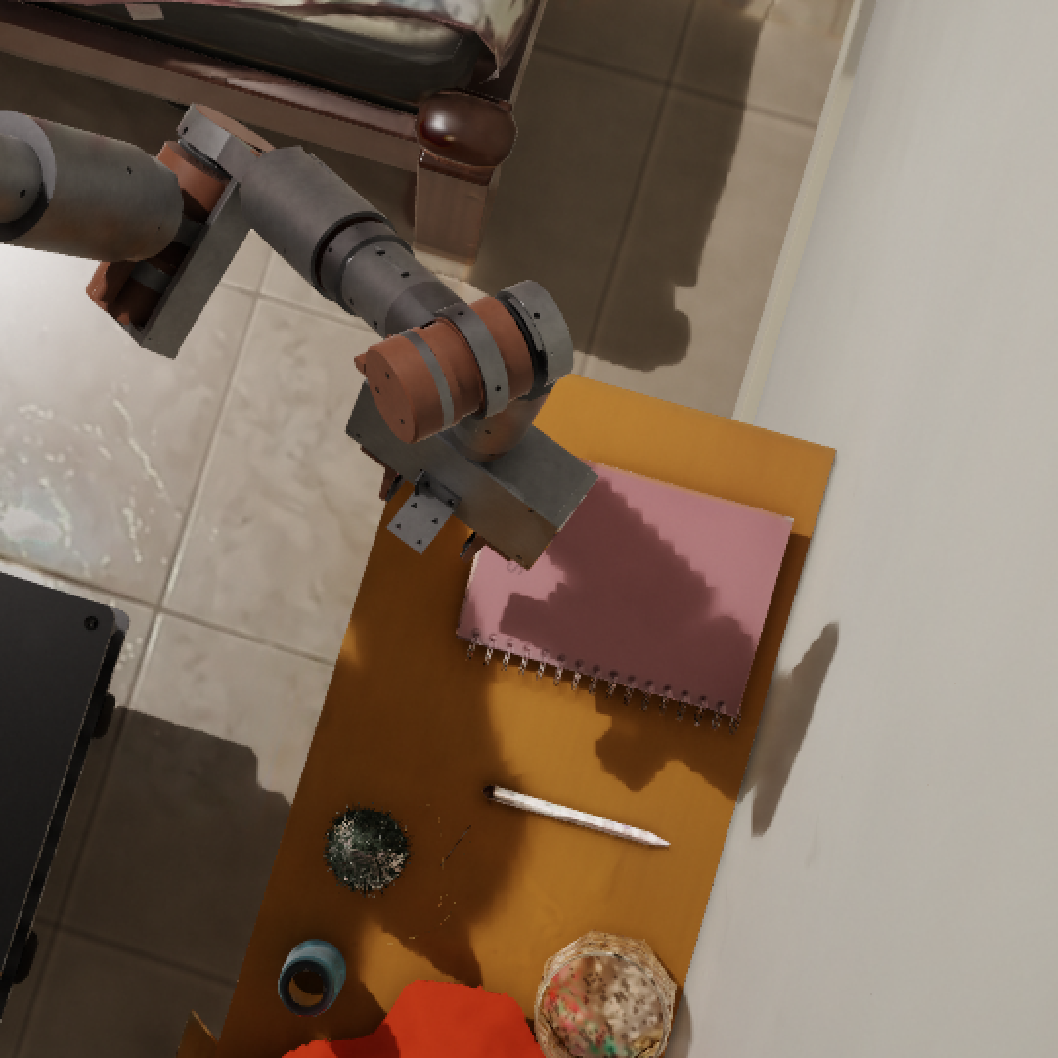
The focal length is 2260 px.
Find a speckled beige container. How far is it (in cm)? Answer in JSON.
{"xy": [601, 1013], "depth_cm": 157.7}
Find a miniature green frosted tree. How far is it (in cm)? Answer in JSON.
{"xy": [352, 849], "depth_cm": 145.8}
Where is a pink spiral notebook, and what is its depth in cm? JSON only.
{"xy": [673, 613], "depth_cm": 159.1}
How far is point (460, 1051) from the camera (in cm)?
153.0
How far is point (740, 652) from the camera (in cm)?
158.4
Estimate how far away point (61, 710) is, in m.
2.01
